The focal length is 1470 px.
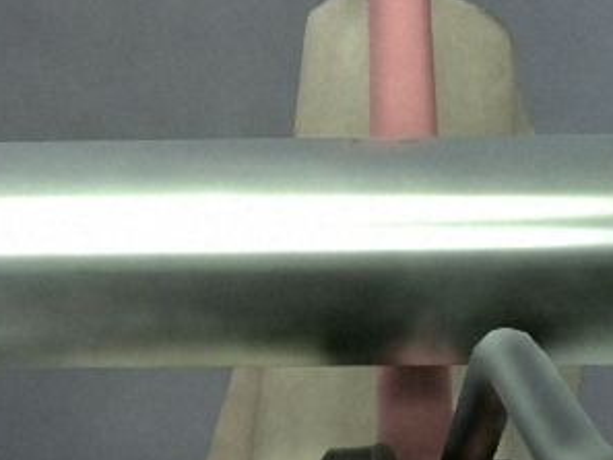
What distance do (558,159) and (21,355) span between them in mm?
38

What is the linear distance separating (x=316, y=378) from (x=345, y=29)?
0.06 metres

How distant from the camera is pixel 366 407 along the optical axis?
0.18 metres

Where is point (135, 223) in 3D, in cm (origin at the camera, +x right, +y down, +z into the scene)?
(-1.1, 0.0, 9.5)

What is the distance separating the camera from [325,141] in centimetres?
10.0

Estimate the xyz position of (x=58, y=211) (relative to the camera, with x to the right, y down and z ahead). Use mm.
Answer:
(-16, -1, 96)

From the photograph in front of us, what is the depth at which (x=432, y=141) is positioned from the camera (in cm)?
9.9

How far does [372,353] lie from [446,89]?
0.394ft

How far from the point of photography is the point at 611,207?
9.4 cm

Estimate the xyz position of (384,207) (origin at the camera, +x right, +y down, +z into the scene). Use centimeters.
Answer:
(0.5, -0.1, 9.5)

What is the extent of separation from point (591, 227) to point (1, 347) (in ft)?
0.13

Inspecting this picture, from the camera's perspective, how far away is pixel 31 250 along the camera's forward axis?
95mm

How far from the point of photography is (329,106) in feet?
0.67

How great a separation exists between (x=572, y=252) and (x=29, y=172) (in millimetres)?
36

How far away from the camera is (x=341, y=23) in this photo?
21.2cm

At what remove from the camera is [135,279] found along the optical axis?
9.5cm

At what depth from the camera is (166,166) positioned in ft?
0.32
